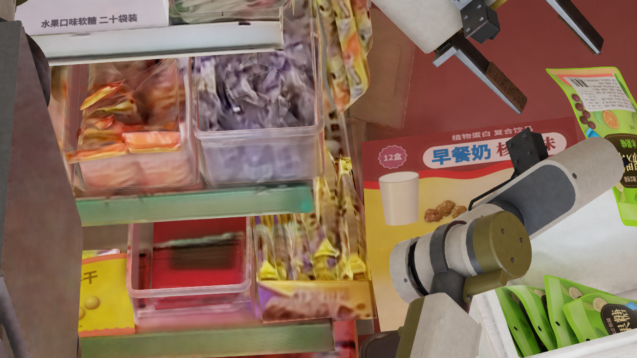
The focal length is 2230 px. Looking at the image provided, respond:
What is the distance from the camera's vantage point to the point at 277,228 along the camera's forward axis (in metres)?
2.815

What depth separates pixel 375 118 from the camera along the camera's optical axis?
3157 millimetres

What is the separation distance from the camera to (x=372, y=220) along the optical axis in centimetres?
270.9

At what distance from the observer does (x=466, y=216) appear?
1.746 m

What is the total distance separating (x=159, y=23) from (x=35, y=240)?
65.5 cm

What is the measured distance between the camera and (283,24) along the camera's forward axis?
2609 mm

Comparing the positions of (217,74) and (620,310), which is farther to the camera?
(217,74)

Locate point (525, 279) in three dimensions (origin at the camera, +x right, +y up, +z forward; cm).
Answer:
(21.7, -10.6, 234.6)

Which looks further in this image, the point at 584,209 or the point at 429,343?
the point at 584,209

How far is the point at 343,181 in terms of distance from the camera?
285.0cm

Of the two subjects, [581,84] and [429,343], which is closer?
[429,343]

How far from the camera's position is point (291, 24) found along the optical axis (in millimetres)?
2612

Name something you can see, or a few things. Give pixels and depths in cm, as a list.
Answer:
- clear bin [225,305]: 280.2 cm

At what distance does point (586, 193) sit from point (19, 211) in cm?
44.6

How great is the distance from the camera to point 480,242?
1623 millimetres

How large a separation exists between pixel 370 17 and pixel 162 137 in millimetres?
424

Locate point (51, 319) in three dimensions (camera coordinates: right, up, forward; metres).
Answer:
(-0.220, -0.116, 1.842)

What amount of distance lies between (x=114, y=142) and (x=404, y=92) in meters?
0.689
